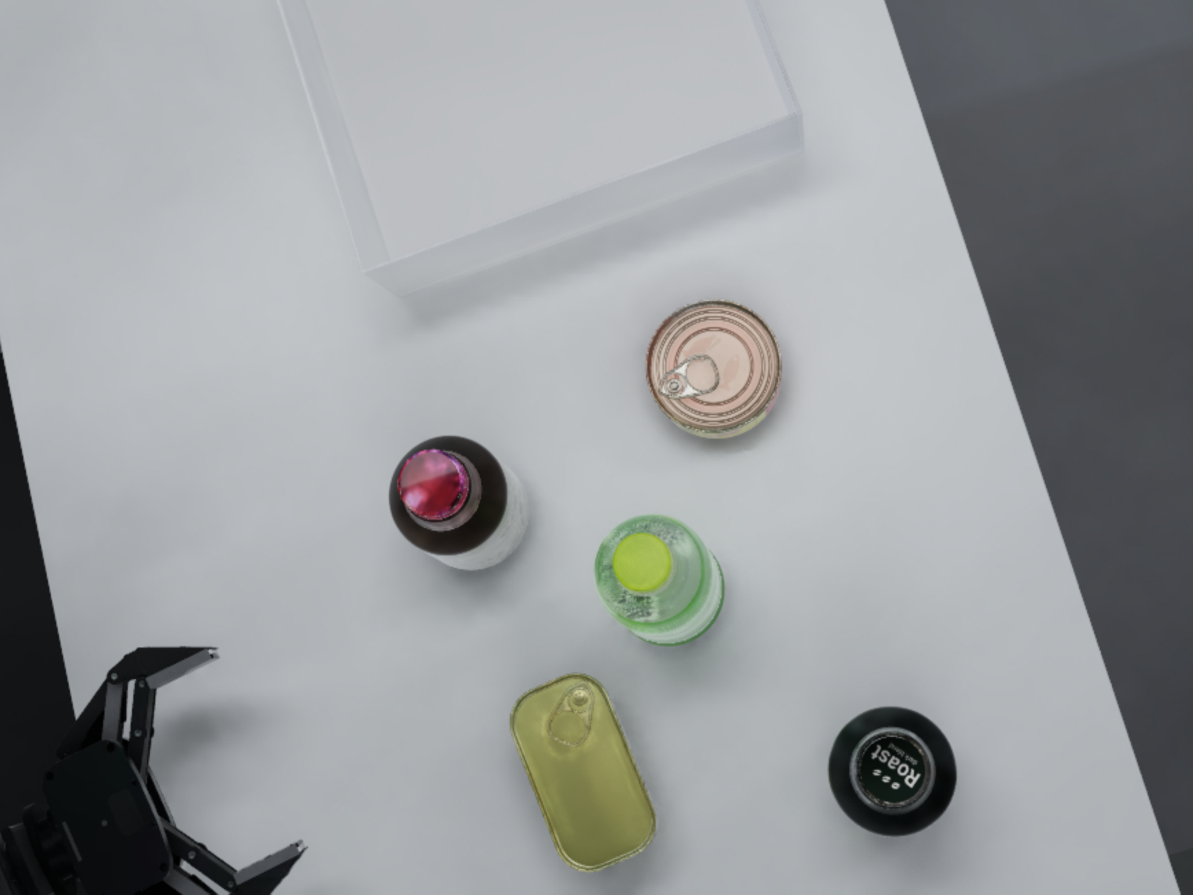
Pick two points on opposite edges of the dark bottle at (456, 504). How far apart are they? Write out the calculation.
Physical size ≈ 6.6 cm
Opposite edges: (415, 546), (501, 460)
Size in the image = sqrt((501 - 415)^2 + (546 - 460)^2) = 122 px
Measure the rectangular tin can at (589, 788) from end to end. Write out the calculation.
Physical size ≈ 10.2 cm
Opposite edges: (547, 681), (619, 861)
Size in the image = sqrt((619 - 547)^2 + (861 - 681)^2) = 194 px
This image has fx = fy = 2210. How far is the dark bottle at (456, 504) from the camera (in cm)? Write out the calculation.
Depth = focal length * physical size / size in the image = 2210 * 6.6 / 122 = 119.6 cm
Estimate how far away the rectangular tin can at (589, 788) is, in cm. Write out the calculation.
Depth = focal length * physical size / size in the image = 2210 * 10.2 / 194 = 116.2 cm
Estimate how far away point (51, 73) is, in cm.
139.4
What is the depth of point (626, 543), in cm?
111.8
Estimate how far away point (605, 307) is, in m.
1.309
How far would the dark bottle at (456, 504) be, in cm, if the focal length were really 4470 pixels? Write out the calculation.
Depth = focal length * physical size / size in the image = 4470 * 6.6 / 122 = 241.8 cm
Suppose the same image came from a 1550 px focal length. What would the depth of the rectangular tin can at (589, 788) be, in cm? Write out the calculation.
Depth = focal length * physical size / size in the image = 1550 * 10.2 / 194 = 81.5 cm
